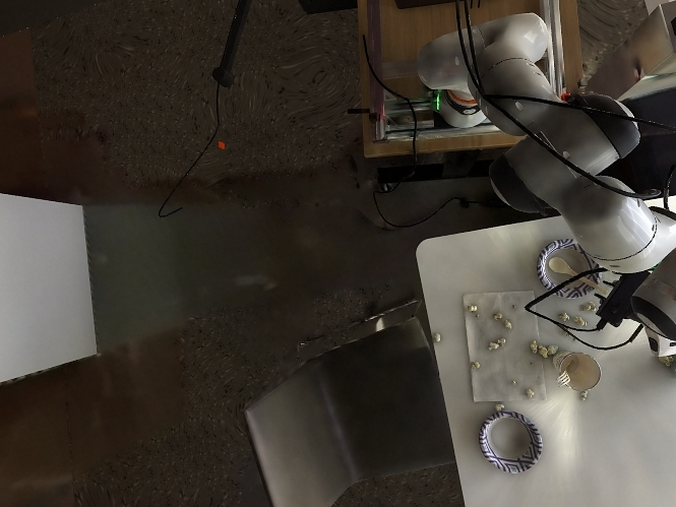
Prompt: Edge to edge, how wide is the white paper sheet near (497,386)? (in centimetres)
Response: I'd say 18 centimetres.

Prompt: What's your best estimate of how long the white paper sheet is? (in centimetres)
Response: Probably 28 centimetres.

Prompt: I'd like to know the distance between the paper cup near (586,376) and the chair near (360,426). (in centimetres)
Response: My estimate is 77 centimetres.

